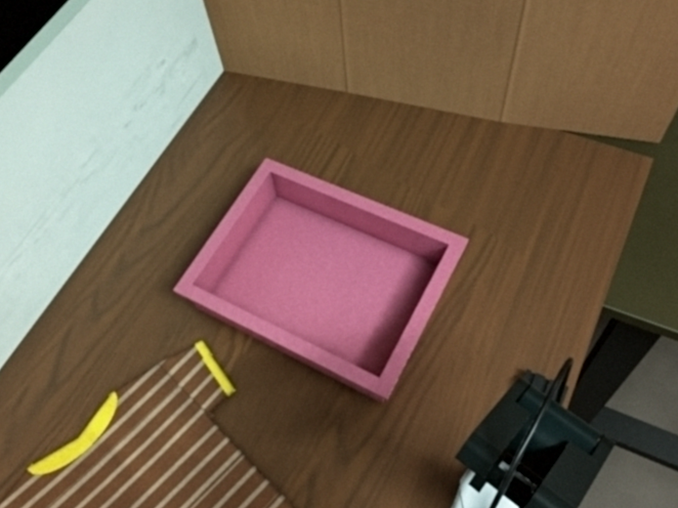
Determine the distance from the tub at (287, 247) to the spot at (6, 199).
45 centimeters
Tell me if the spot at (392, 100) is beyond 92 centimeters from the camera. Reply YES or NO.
YES
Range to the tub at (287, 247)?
122 centimeters
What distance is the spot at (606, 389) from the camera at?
155 centimeters
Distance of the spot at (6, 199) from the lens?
100 centimeters
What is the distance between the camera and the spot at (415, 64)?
126 centimeters
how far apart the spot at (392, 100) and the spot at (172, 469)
77 centimeters
